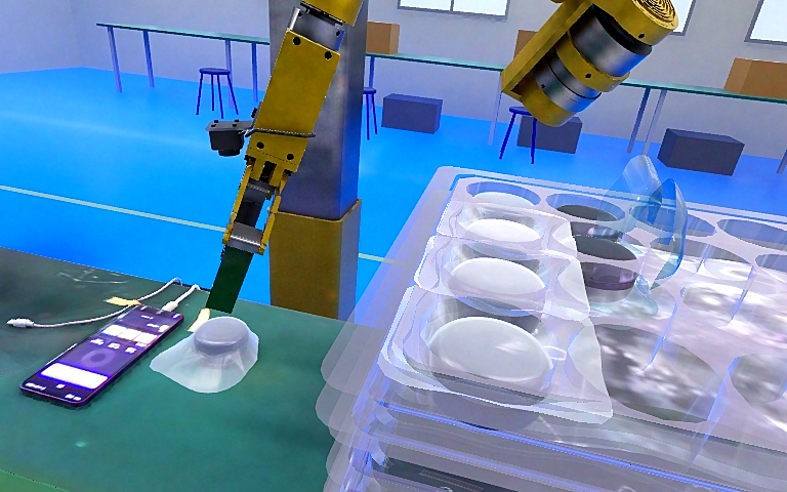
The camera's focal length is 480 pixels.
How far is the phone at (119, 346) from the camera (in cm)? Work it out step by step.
Physical size ≈ 15.9 cm
Opposite edges: (45, 398), (174, 309)
Apparent size = √((174 - 45)² + (398 - 309)²) = 157 px
Distance = focal length × physical size / apparent size = 480 × 15.9 / 157 = 48.6 cm
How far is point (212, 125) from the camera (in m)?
0.37
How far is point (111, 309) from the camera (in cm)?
58.2
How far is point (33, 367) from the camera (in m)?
0.48
